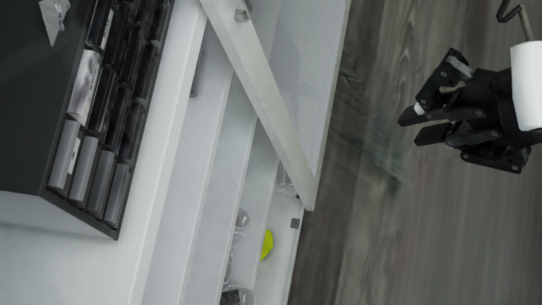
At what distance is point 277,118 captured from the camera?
1383 mm

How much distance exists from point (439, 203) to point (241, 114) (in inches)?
31.13

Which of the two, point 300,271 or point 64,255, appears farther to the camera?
point 300,271

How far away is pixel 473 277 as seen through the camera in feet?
6.363

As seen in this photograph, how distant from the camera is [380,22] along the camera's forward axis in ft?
7.173

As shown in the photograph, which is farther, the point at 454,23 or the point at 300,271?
the point at 454,23

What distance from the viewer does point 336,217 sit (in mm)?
2040

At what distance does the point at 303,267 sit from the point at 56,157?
134.7 centimetres

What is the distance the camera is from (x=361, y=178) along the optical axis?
206.0cm

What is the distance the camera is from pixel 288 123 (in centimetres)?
148.2

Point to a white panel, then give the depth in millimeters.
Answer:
[280,68], 1362 millimeters

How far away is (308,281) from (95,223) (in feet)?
4.029

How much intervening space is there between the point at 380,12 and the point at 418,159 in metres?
0.434

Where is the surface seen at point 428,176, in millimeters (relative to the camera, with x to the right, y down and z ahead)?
(400, 60, 2034)

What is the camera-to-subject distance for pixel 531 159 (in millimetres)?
2005

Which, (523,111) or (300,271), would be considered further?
(300,271)

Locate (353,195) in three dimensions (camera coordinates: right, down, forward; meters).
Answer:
(0.211, 0.111, 2.050)

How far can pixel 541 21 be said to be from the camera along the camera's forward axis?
211.2 centimetres
